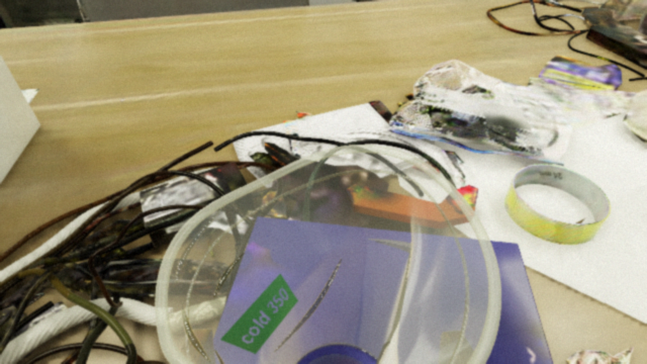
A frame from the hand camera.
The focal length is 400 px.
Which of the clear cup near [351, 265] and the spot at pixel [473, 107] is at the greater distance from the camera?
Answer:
spot at pixel [473, 107]
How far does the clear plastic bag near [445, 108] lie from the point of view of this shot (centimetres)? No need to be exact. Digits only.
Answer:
46
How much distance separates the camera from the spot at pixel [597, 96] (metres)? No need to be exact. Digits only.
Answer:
0.54
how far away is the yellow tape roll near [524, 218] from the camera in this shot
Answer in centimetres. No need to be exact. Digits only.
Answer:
36
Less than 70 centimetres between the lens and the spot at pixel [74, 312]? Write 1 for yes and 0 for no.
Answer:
1
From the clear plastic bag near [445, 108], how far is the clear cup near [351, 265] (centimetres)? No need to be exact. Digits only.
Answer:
33
